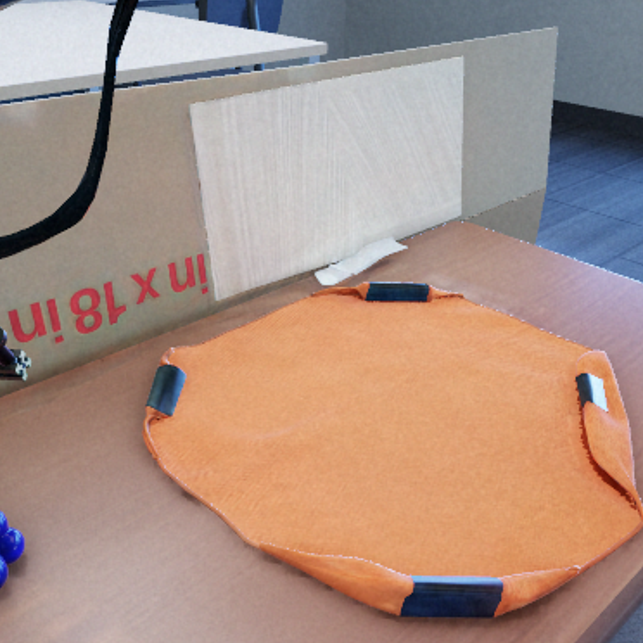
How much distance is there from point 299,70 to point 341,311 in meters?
0.188

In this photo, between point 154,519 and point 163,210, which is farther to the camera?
point 163,210

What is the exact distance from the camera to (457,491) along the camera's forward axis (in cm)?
37.4

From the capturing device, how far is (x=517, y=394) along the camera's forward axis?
45.5cm

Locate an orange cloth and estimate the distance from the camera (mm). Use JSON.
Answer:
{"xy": [458, 413], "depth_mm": 436}

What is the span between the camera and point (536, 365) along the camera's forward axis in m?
0.488

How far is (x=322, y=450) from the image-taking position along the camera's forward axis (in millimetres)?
401

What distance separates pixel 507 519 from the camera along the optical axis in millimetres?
356

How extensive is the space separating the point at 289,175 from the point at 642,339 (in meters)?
0.297

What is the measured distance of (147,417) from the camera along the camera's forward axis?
1.361 ft

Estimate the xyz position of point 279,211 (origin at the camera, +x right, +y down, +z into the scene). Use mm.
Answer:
(-34, -87, 571)

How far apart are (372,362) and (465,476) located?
125 mm

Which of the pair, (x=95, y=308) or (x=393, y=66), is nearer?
(x=95, y=308)

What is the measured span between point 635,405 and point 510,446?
4.00 inches

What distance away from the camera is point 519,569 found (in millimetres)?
329

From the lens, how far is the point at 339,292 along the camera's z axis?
57.4 cm

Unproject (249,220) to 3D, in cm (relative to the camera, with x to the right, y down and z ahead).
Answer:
(-5.6, -7.8, 55.3)

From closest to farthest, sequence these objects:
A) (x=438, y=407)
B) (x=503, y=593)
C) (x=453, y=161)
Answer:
(x=503, y=593) → (x=438, y=407) → (x=453, y=161)
